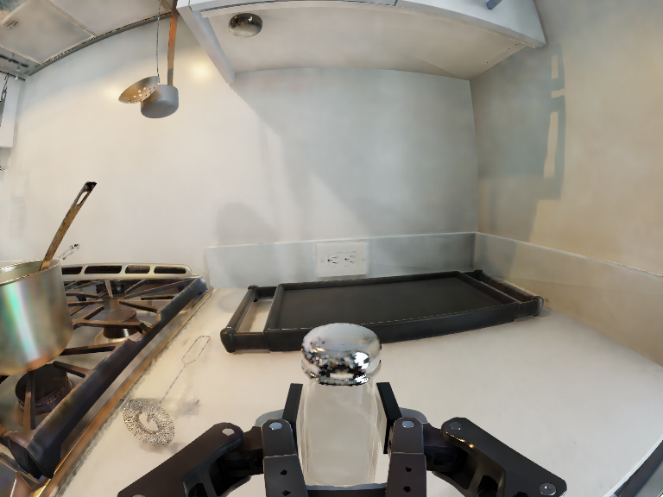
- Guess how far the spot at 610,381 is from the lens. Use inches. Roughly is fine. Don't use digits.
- Eight inches
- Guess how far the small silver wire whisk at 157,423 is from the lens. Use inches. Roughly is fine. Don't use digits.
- Seven inches
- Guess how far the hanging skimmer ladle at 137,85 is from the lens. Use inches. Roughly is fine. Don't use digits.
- Twelve inches
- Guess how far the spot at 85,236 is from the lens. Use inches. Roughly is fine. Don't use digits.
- Twenty-four inches
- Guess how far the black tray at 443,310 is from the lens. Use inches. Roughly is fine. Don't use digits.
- Sixteen inches
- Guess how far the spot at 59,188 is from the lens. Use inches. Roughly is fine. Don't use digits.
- Twenty-three inches
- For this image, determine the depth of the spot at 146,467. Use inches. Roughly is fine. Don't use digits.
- Six inches
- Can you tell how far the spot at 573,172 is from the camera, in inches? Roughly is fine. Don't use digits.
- Fifteen inches
